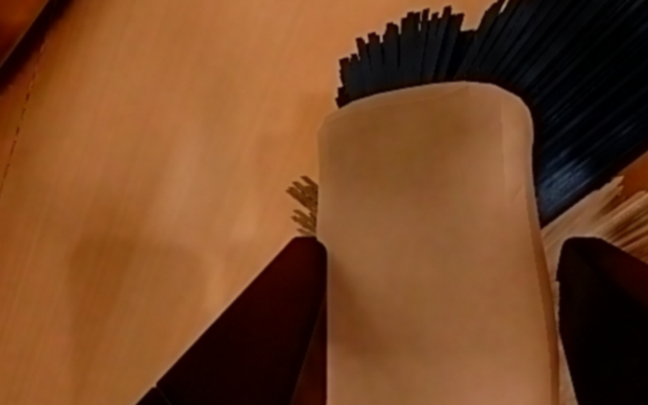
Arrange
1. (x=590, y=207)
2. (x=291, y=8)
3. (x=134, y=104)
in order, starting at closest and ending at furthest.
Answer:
(x=590, y=207), (x=291, y=8), (x=134, y=104)

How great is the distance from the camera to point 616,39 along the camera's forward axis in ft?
0.295

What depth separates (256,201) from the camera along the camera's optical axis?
16.3 cm

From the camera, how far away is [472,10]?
13.6 cm

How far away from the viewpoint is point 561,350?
0.087 m

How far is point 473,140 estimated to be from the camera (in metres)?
0.071

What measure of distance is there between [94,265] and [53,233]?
0.016m

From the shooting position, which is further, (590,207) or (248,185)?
(248,185)

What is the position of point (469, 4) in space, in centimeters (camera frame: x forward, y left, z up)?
(13.6, -2.9, 3.9)

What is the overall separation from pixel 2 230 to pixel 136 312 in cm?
5.1

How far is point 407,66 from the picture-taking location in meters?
0.093

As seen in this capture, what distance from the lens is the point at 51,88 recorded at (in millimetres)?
184

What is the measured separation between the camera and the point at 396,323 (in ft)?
0.261

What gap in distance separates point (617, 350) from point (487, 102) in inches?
1.12

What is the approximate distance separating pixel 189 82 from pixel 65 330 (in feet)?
0.266

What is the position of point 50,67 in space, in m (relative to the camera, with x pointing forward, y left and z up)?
(0.184, 0.073, 0.036)

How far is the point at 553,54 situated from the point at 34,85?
14.8cm

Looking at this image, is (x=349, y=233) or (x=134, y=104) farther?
(x=134, y=104)

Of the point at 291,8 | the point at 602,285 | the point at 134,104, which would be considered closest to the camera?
the point at 602,285

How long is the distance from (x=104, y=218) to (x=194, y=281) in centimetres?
3.1

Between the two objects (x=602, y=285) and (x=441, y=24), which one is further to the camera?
(x=441, y=24)

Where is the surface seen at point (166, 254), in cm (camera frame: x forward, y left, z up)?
(17.6, 4.0, -1.3)

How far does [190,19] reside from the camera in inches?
6.43
